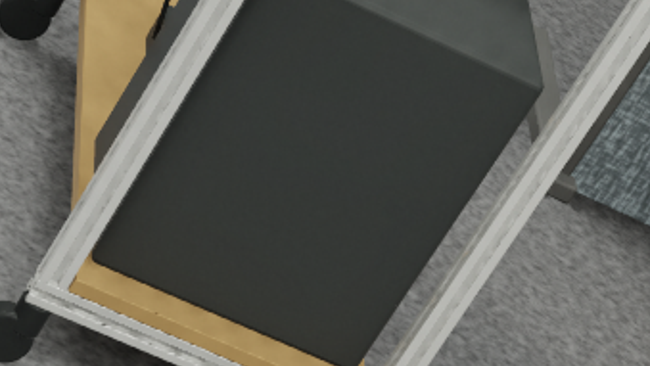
How far into the scene is the spot at pixel column 349, row 213, counting from the camera? I'd say 2.33 m.
Range to the spot at pixel column 332, row 305? I'd estimate 2.37 m.
camera to the spot at pixel column 351, row 340 distance pls The camera is 2.39 m from the spot at pixel column 351, row 340.
Pick the nearer of the spot at pixel column 618, row 274 and the spot at pixel column 407, row 267. The nearer one is the spot at pixel column 407, row 267.
What distance separates the spot at pixel column 388, row 353 from the camera? It's about 2.64 m away.
